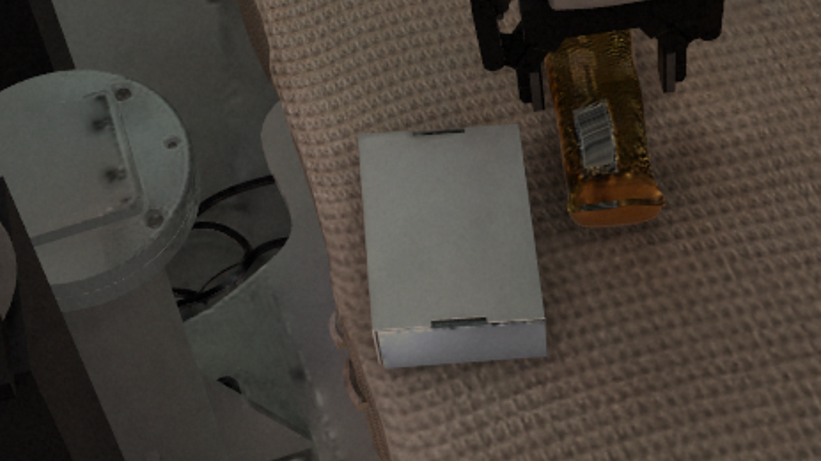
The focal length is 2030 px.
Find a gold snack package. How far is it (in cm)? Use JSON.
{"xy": [610, 160], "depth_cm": 111.0}
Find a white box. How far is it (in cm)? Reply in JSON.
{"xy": [433, 224], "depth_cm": 110.5}
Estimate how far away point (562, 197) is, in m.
1.157
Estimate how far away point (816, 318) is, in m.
1.091
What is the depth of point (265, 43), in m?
1.358
